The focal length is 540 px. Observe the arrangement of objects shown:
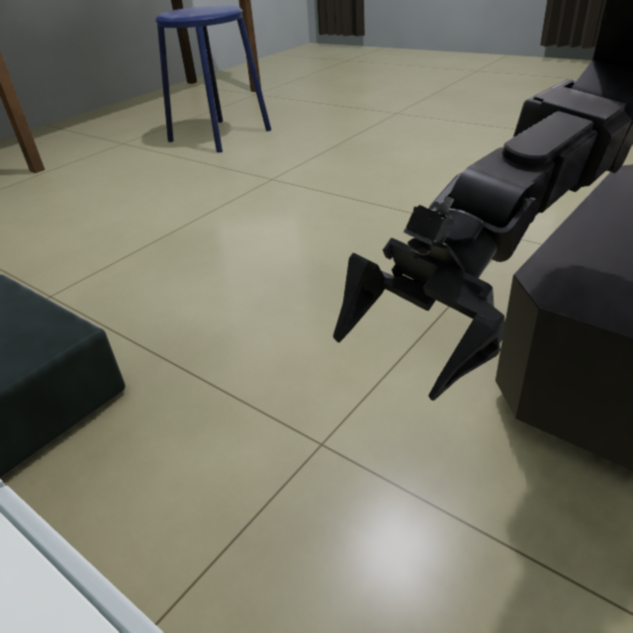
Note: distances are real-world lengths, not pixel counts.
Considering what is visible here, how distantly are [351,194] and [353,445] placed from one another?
969 millimetres

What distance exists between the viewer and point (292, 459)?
2.762 ft

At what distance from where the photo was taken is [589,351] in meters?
0.695

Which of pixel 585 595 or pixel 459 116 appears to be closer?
pixel 585 595

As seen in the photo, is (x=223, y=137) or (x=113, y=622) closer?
(x=113, y=622)

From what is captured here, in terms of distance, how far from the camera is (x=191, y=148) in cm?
208.3

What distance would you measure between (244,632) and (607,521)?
19.29 inches

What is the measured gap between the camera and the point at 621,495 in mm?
752

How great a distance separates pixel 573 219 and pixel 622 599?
0.567 meters

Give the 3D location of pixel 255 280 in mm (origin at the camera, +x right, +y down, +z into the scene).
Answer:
(-143, -85, 1275)

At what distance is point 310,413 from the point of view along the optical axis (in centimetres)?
91.7

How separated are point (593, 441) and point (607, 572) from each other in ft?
0.559

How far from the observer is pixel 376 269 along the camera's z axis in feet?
1.650

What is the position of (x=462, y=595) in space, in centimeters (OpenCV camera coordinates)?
(17.7, 33.9, 65.7)

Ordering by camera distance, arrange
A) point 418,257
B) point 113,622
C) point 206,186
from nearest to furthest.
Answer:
1. point 113,622
2. point 418,257
3. point 206,186

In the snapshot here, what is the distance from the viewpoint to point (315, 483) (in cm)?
80.3

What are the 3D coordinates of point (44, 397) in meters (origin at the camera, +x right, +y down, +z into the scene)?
(-0.432, 0.128, 0.858)

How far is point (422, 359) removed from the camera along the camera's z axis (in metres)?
1.009

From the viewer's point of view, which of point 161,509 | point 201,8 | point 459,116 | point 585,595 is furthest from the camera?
point 459,116

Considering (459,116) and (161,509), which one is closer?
(161,509)

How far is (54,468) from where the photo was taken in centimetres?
86.0

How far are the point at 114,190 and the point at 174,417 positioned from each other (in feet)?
3.703

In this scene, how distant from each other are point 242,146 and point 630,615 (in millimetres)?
1858
